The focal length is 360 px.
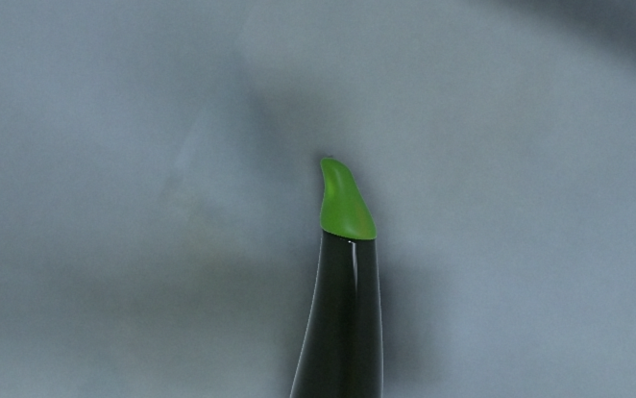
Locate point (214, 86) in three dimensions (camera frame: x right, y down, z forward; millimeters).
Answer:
(-44, -52, 178)

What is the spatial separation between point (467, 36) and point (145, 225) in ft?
0.592

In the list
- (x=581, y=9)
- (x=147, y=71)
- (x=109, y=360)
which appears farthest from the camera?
(x=109, y=360)

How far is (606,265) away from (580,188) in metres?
0.038

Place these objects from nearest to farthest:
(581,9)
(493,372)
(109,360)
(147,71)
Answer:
1. (581,9)
2. (493,372)
3. (147,71)
4. (109,360)

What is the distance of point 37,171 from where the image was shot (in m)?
0.217

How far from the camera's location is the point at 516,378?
159mm

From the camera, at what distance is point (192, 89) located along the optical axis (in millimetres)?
182

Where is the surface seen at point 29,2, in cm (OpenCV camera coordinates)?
(-13.0, -9.2, 19.9)

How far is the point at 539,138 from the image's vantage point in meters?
0.137

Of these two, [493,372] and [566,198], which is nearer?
[566,198]

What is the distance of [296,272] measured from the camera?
0.184 metres

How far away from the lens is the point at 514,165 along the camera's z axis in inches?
5.60

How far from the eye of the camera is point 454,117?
0.147 metres

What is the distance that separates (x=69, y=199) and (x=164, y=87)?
8.2 centimetres

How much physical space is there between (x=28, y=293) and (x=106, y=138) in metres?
0.106

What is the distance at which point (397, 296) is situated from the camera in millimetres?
170

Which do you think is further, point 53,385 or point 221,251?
point 53,385

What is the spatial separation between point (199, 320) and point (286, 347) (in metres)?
0.049

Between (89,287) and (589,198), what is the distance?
0.258 meters

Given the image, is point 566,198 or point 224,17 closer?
point 566,198

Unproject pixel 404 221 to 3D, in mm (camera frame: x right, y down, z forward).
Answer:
(42, 11, 162)

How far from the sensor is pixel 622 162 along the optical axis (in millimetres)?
128
